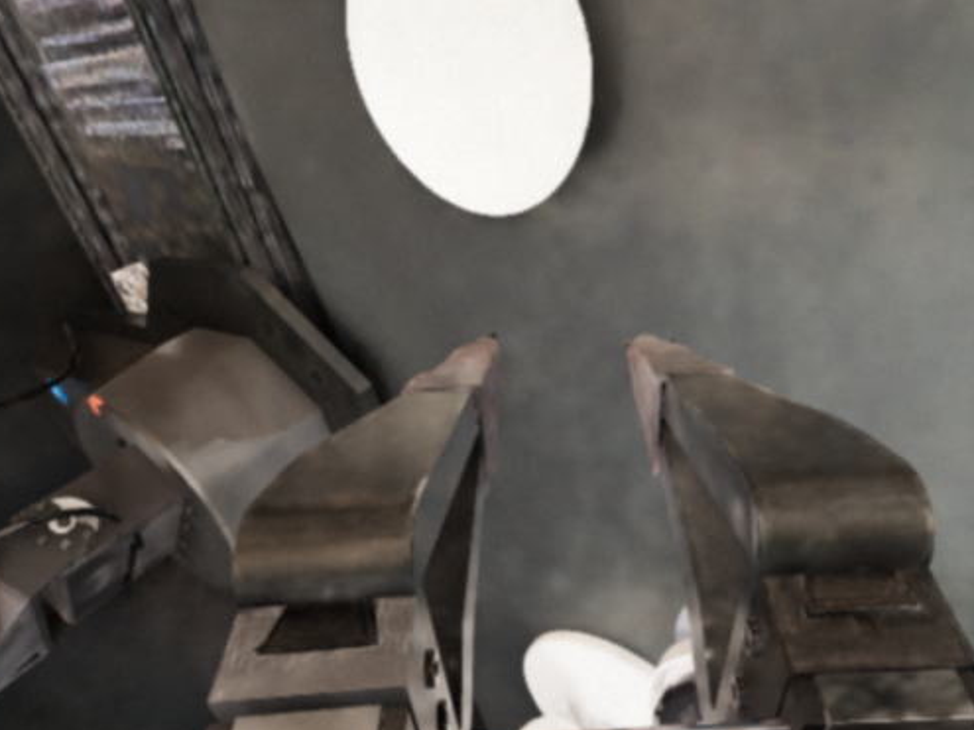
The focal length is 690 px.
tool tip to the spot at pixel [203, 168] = 264 mm
